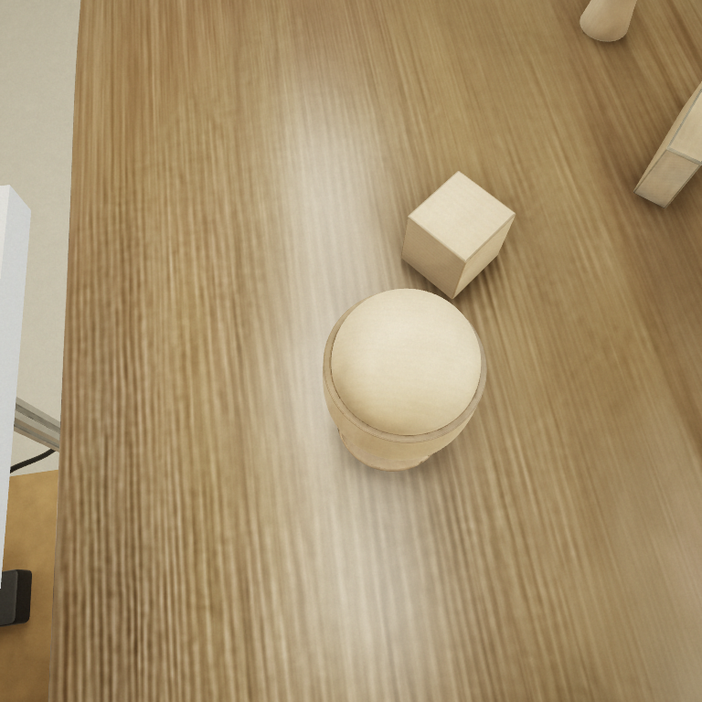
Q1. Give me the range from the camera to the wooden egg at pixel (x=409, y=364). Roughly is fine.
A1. 14 cm.

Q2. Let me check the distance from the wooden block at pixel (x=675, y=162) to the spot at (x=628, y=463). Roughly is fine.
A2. 12 cm.

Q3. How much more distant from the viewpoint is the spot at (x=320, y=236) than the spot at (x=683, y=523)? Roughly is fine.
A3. 4 cm.

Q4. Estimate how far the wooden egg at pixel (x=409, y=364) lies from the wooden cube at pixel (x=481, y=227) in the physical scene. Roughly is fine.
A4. 9 cm.

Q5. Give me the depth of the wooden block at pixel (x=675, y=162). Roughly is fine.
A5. 23 cm.

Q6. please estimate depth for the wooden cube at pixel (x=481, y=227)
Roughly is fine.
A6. 21 cm.

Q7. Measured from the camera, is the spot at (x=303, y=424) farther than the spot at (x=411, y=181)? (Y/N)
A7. N.

